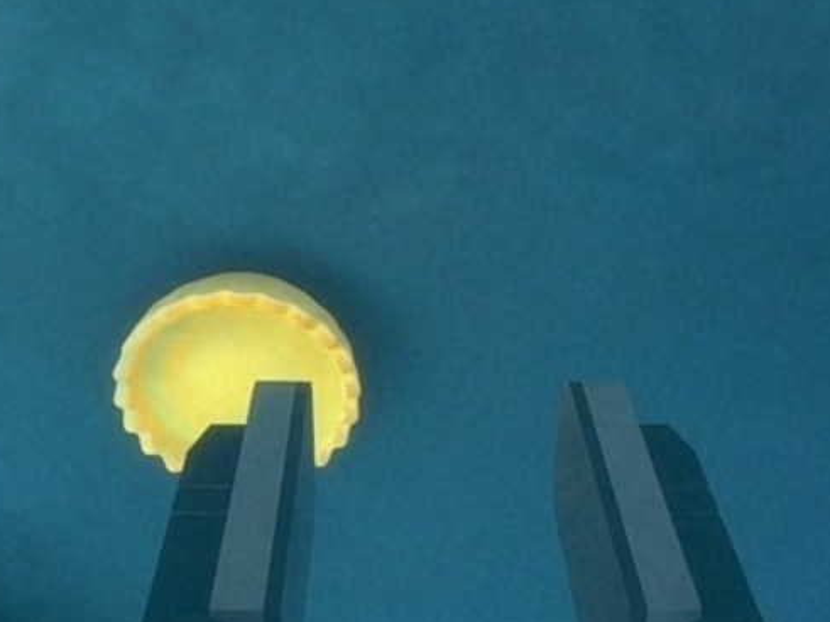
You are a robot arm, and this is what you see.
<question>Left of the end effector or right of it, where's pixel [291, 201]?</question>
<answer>Left</answer>
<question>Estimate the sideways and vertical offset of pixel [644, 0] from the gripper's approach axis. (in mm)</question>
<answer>39 millimeters right, then 32 millimeters up</answer>
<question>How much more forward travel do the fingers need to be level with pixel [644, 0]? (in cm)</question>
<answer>8.3 centimeters</answer>
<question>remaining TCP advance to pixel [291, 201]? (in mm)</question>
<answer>84 millimeters</answer>
